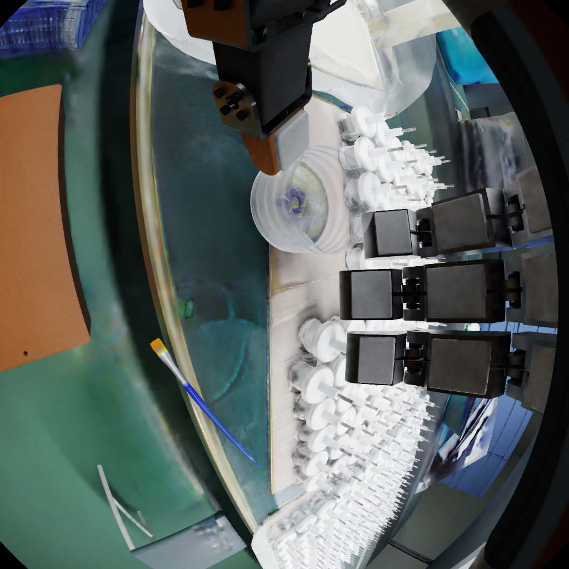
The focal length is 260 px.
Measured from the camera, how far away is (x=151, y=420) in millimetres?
834

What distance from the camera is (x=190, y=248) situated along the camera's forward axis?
0.529 feet

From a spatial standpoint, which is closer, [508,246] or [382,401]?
[508,246]

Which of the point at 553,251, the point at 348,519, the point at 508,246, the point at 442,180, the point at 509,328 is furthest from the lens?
the point at 509,328

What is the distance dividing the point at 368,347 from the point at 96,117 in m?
0.974

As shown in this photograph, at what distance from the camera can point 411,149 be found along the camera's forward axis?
0.813 feet

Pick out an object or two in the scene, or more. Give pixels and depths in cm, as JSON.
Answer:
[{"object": "clear plastic pot", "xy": [335, 214], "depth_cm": 17.5}]

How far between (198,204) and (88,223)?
74.0 cm

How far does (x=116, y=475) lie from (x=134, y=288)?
2.626 feet

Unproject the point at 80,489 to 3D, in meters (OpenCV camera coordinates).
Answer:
(-0.840, 0.847, 0.614)

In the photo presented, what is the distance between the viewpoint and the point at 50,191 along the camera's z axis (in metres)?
0.354

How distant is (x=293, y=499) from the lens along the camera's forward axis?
0.887ft

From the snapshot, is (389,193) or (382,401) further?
(382,401)

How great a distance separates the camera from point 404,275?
143 millimetres

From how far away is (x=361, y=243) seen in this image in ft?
0.891

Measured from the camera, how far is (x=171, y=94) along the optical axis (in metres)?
0.132

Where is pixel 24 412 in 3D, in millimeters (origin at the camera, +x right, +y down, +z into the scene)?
(-887, 435, 506)

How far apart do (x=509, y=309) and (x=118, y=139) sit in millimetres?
977
